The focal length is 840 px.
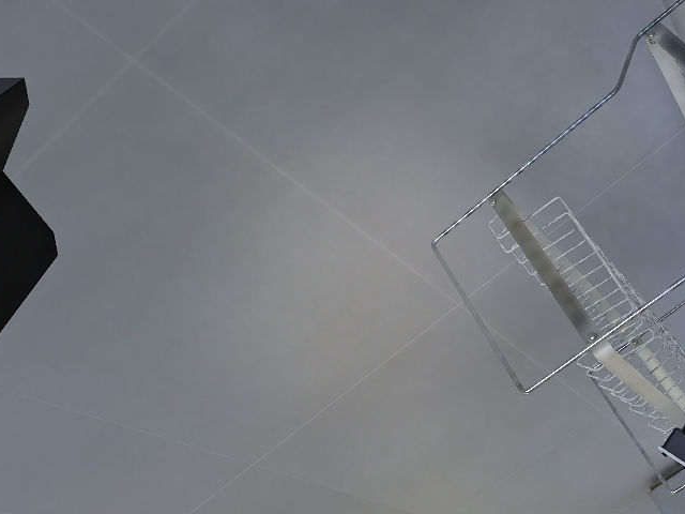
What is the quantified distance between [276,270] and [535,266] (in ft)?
1.129

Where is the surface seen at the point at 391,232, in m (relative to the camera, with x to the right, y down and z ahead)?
(0.057, -0.028, 0.992)

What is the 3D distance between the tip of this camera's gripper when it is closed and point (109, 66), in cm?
64.5

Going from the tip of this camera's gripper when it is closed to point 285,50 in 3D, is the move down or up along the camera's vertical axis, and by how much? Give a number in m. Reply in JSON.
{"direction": "up", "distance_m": 0.169}

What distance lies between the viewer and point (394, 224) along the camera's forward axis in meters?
0.983

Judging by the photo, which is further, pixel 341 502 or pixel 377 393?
pixel 341 502

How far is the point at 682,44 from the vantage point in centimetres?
71.9

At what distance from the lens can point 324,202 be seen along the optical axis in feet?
3.002

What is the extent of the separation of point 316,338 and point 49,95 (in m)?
0.496

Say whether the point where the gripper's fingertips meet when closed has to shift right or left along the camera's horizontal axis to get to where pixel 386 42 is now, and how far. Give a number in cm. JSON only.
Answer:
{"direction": "right", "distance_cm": 3.8}

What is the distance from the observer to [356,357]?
1.152 metres

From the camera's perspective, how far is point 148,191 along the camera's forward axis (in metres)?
0.814

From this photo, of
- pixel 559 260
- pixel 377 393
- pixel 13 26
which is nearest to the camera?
pixel 13 26

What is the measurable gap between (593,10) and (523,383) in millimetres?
709

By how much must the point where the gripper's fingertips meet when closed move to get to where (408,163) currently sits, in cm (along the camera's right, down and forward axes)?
(6.8, -8.6, 81.1)

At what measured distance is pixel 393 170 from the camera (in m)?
0.919

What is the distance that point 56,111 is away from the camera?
28.25 inches

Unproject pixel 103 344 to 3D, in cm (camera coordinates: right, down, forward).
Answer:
(-26.6, 9.7, 94.4)

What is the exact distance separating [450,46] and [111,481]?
0.730 meters

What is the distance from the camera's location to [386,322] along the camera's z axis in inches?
44.11

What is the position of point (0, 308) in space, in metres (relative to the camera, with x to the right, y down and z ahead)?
(-0.035, 0.005, 0.086)

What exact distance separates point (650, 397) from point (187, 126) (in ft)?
1.571

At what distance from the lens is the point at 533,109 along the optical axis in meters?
0.932

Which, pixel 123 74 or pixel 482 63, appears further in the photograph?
pixel 482 63

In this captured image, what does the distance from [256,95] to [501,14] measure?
0.253 m

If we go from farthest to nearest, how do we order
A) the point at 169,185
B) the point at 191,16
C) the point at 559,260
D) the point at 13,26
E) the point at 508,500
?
the point at 508,500 → the point at 559,260 → the point at 169,185 → the point at 191,16 → the point at 13,26

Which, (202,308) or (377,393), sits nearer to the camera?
(202,308)
